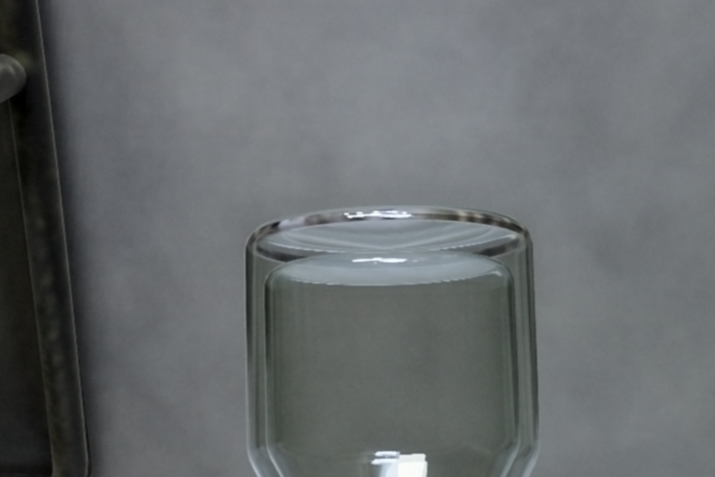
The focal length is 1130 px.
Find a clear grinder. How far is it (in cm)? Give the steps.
Position in the image: (360, 441)
Edge pixels: (246, 437), (540, 430)
Size in the image = sqrt((540 - 246)^2 + (437 - 430)^2) = 294 px
Actual size: about 4.4 cm
Distance = focal length * actual size / size in the image = 1130 * 4.4 / 294 = 16.9 cm
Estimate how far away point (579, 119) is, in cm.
21.7
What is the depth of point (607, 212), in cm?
22.5
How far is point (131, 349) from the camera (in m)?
0.25
